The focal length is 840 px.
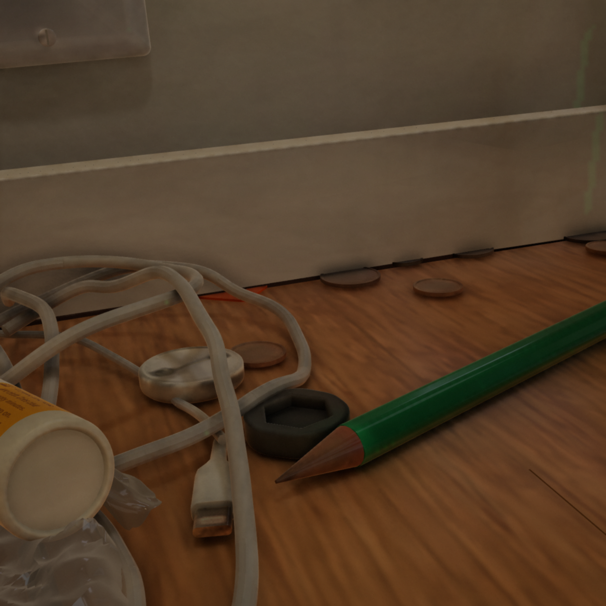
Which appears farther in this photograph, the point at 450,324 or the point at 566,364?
the point at 450,324

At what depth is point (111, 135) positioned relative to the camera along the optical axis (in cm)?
32.7

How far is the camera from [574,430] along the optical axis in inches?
8.52

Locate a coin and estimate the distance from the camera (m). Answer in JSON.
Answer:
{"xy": [435, 287], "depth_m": 0.326}

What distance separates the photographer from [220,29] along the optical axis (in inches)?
12.91

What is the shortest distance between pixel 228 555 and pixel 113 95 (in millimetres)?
207

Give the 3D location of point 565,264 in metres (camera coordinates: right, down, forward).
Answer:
(0.110, -0.016, 0.353)

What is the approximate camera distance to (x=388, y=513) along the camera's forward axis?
7.30 inches

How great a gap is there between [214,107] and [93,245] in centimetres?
7.4

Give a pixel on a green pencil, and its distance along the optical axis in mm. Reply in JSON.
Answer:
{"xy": [390, 418], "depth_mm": 207}

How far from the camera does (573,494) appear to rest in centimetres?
18.9

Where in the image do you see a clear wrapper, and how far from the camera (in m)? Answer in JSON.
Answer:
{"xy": [135, 501], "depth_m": 0.176}

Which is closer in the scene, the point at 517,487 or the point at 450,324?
the point at 517,487

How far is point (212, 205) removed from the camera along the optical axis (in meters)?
0.33

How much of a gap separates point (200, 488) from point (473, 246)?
0.721 feet

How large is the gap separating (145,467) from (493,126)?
223 mm

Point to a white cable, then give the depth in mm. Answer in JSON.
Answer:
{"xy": [184, 289], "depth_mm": 227}

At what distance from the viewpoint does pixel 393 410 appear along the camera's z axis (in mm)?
209

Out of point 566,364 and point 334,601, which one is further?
point 566,364

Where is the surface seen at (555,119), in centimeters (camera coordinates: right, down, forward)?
(11.0, -8.0, 36.7)

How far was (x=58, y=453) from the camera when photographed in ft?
0.49
